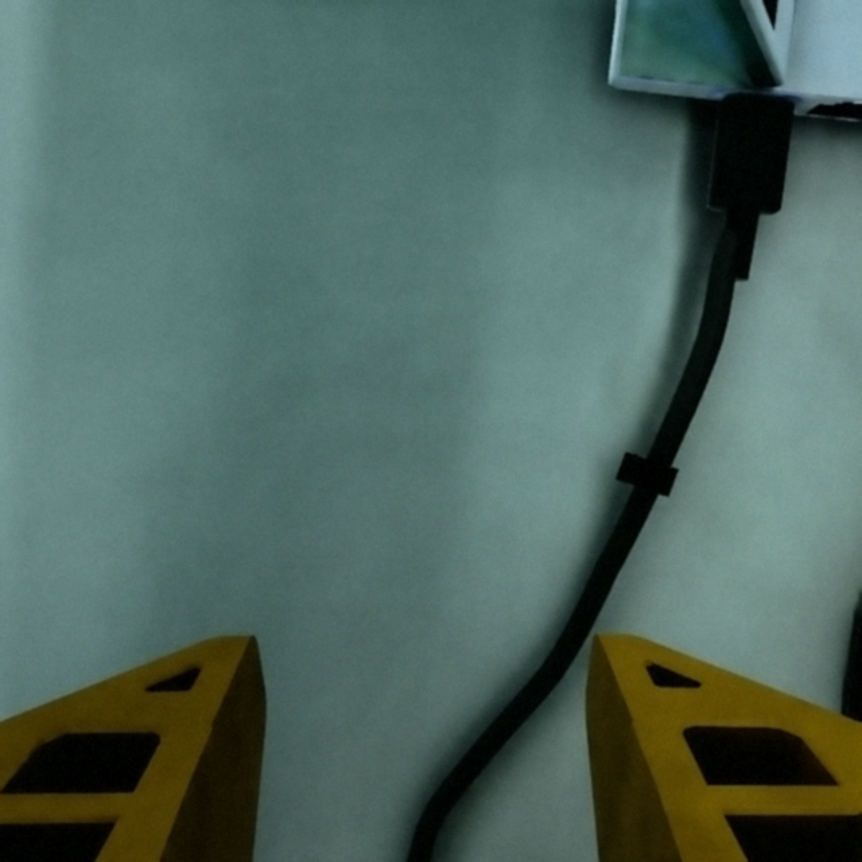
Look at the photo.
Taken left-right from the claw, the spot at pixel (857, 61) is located 8.6 cm to the right.
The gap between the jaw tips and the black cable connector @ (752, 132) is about 13.2 cm.
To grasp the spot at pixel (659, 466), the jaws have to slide right.
